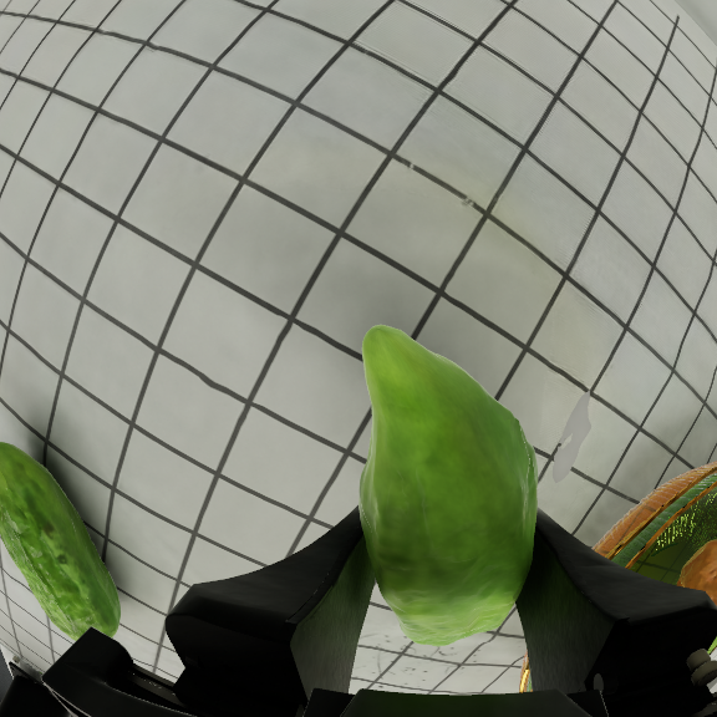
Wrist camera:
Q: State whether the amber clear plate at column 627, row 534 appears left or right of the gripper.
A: right
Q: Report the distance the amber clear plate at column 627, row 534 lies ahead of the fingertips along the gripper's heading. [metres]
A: 0.050
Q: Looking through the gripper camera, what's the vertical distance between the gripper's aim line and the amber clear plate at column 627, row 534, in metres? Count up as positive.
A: -0.043
